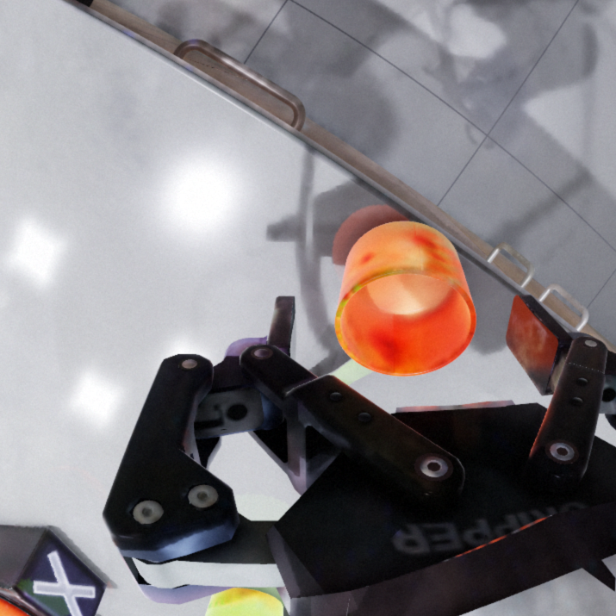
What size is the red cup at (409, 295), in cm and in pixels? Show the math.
Actual size ≈ 6.7 cm
Edge pixels: (397, 376), (420, 223)
Size in pixels = √((420 - 397)² + (376 - 223)²) = 155 px
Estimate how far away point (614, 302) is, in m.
1.23
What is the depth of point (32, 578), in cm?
24.4
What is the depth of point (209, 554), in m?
0.06
